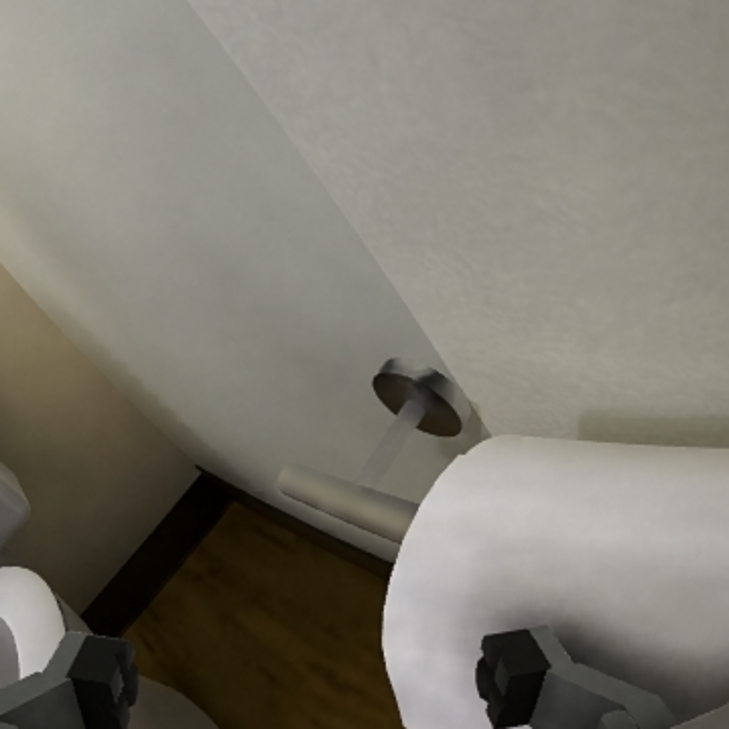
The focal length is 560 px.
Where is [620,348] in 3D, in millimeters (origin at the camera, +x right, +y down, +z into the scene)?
(86, -3, 174)

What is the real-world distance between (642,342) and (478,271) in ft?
0.20

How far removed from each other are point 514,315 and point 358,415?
176 mm

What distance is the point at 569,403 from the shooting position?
0.21m

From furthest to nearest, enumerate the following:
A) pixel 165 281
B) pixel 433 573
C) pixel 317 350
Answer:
pixel 165 281 > pixel 317 350 > pixel 433 573

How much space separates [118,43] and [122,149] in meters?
0.07

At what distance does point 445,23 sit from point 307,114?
0.211 ft

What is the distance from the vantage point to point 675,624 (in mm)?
105

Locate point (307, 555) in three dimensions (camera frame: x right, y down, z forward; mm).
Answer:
(-91, 335, 937)

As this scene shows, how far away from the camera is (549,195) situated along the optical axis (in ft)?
0.47

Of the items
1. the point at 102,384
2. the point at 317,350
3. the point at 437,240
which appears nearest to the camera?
the point at 437,240

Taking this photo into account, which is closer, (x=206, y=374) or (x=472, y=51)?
(x=472, y=51)

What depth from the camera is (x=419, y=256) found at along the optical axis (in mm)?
196

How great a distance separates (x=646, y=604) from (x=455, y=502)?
0.07 metres

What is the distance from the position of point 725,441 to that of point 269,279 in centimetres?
21.9

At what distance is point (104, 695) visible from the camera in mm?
90

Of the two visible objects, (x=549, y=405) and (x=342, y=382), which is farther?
(x=342, y=382)

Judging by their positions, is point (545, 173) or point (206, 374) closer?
point (545, 173)

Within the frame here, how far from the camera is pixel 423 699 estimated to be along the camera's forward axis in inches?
6.21

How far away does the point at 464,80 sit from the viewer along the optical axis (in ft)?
0.42

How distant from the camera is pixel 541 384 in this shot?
216mm

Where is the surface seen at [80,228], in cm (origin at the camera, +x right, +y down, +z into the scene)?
(-22.4, -10.3, 39.1)

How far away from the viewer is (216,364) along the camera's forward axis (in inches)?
17.59
